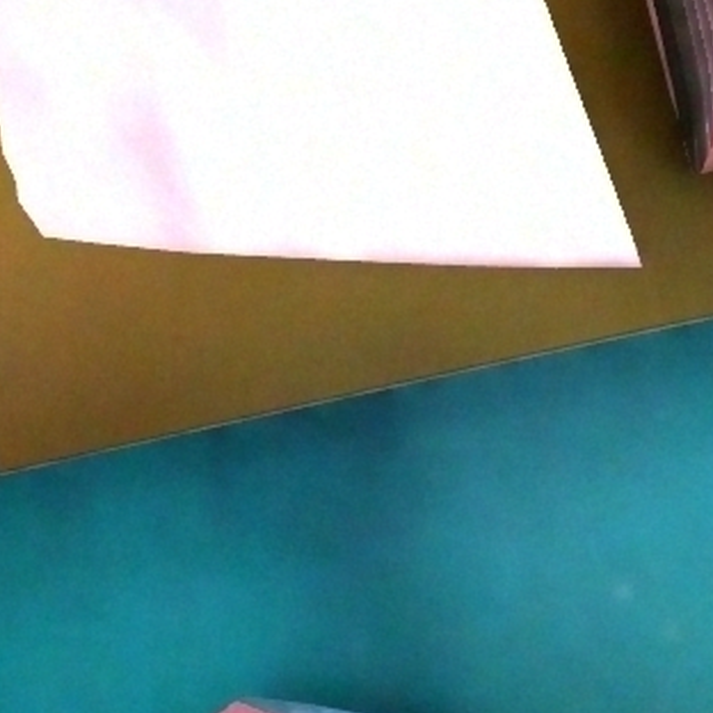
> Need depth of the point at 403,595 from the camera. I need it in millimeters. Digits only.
326
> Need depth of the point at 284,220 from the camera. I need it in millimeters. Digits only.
265
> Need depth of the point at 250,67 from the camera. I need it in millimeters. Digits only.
269
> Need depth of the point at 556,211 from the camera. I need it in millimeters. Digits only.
261
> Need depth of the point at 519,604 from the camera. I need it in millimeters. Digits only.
324
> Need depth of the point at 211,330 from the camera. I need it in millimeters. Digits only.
264
